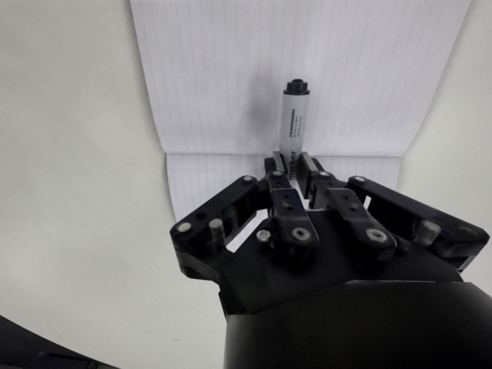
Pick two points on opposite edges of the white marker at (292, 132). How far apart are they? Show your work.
Actual size ~ 1.7 cm
Edge pixels: (280, 131), (304, 134)
Size in pixels = sqrt((304 - 280)**2 + (134 - 131)**2) = 24 px
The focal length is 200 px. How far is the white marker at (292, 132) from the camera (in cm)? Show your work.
Distance = focal length * actual size / size in pixels = 200 * 1.7 / 24 = 14.2 cm
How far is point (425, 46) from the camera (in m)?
0.146
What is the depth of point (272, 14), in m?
0.138
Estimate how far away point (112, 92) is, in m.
0.174
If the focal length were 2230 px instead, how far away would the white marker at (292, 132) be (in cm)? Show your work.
Distance = focal length * actual size / size in pixels = 2230 * 1.7 / 24 = 158.0 cm
